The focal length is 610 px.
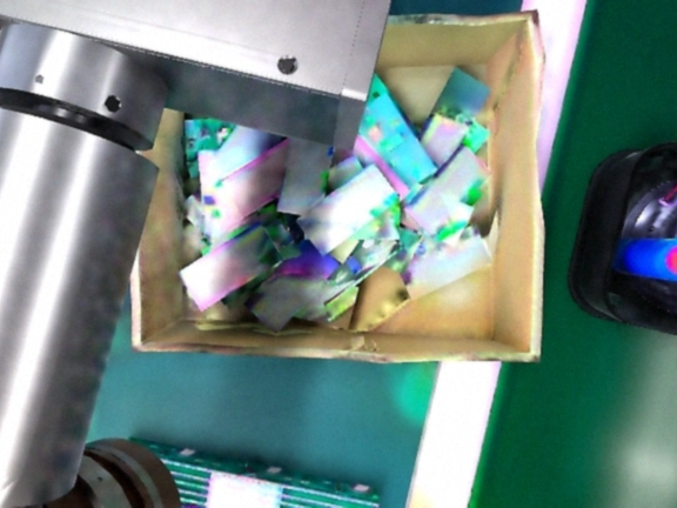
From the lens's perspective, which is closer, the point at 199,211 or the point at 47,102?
the point at 47,102

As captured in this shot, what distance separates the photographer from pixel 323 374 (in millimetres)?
410

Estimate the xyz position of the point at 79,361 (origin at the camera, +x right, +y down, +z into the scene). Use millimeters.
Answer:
(-60, 25, 138)

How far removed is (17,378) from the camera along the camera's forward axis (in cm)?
12.7

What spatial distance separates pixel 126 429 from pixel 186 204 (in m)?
0.16

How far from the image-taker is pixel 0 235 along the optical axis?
126 millimetres

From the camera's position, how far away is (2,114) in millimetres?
129

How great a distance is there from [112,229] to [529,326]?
0.25 metres

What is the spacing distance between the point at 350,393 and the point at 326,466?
0.05 metres

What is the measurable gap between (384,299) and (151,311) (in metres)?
0.15

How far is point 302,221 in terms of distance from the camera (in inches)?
14.24

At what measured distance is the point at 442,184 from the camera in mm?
385

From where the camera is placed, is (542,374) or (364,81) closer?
(364,81)

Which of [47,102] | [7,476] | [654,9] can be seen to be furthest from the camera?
[654,9]

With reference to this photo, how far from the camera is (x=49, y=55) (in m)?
0.13

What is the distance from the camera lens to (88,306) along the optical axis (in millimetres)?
138

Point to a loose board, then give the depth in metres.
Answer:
(249, 189), 0.373 metres

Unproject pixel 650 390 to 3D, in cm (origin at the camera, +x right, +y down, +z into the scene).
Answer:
(20.5, 9.0, 41.5)
